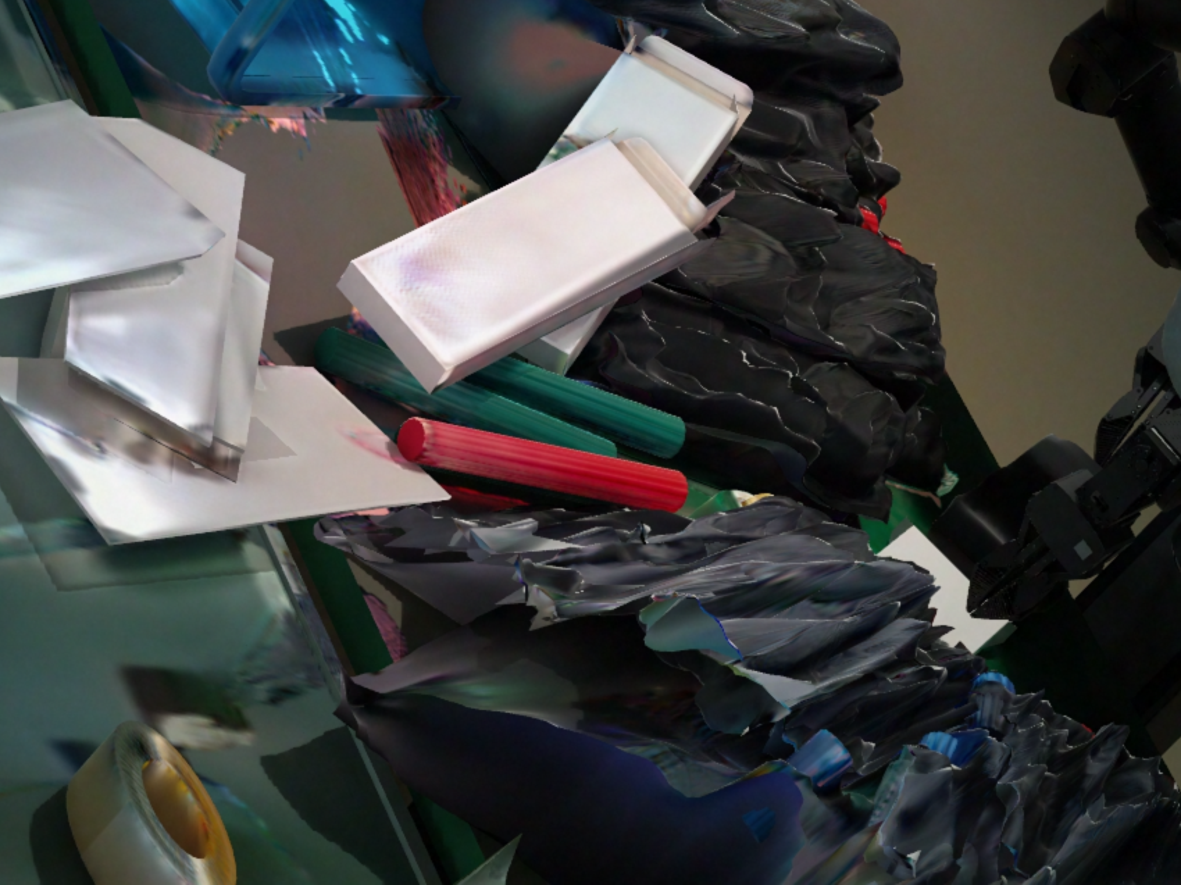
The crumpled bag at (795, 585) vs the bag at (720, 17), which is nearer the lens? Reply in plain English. The crumpled bag is closest.
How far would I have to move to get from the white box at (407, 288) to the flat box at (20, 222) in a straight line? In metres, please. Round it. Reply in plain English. Approximately 0.4 metres.
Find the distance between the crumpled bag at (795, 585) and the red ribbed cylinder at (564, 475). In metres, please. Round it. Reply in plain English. roughly 0.3 metres
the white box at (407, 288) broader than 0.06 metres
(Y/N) Y
